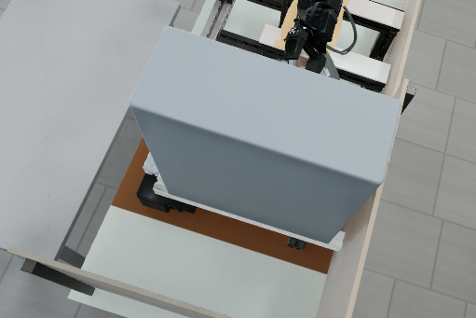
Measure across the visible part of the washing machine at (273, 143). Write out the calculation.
True size ≈ 37.5 cm
Endpoints: (130, 97), (383, 178)
Apparent size = √((383 - 130)² + (178 - 97)²) = 266 px
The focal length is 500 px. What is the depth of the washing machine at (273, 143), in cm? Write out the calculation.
Depth = focal length · true size / apparent size = 500 · 37.5 / 266 = 70.5 cm
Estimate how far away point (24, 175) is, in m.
1.211
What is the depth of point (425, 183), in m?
2.188
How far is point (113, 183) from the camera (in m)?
2.008
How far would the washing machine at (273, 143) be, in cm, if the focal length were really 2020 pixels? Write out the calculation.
Depth = focal length · true size / apparent size = 2020 · 37.5 / 266 = 284.8 cm
